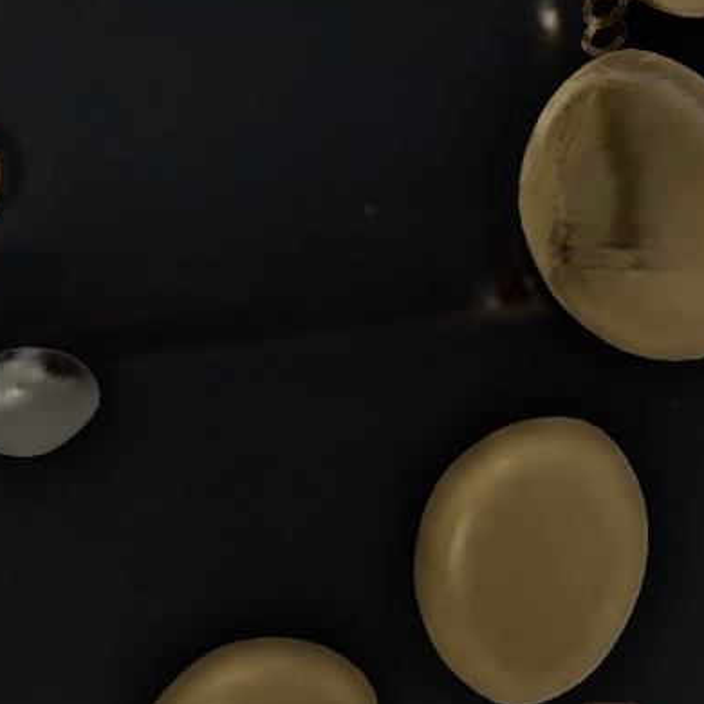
Operator: How far apart are the spot at pixel column 103, row 475 and the spot at pixel column 555, row 423 in real space, point to point?
Robot: 42 mm.
Operator: Camera distance of the spot at pixel column 103, row 475?
Robot: 125 mm.
Operator: What's the depth of the spot at pixel column 204, row 587 in this frame?
Robot: 127 mm.
Operator: Tell me the distance from the camera to the spot at pixel column 585, row 457.
Robot: 118 mm.
Operator: Give an estimate of the distance between the spot at pixel column 204, row 587 and the spot at pixel column 556, row 602.
Robot: 33 mm.
Operator: Camera-to-spot at pixel column 268, row 643 range?
Robot: 122 mm.
